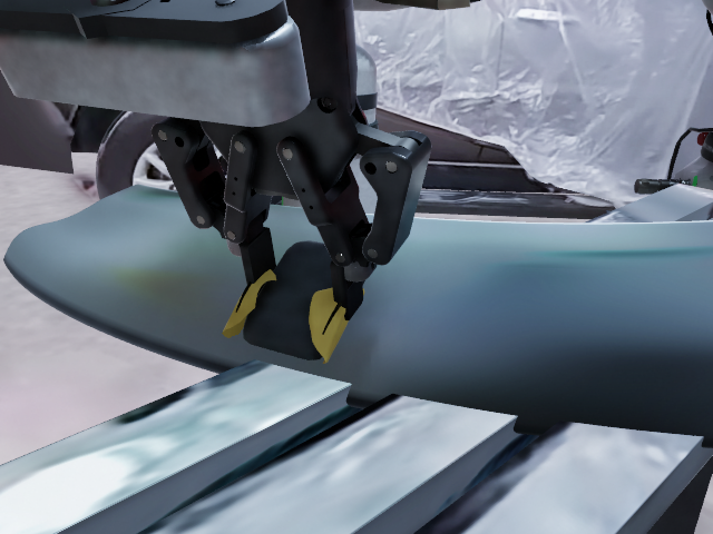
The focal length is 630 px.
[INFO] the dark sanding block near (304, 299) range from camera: 337 millimetres.
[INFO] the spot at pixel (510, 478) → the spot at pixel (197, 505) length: 128 millimetres.
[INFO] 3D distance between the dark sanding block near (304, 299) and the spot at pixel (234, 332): 44 millimetres.
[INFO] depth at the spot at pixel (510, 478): 263 millimetres.
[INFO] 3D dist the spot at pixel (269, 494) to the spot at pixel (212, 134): 167 millimetres.
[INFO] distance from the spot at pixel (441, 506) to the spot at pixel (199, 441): 111 millimetres.
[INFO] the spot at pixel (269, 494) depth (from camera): 252 millimetres.
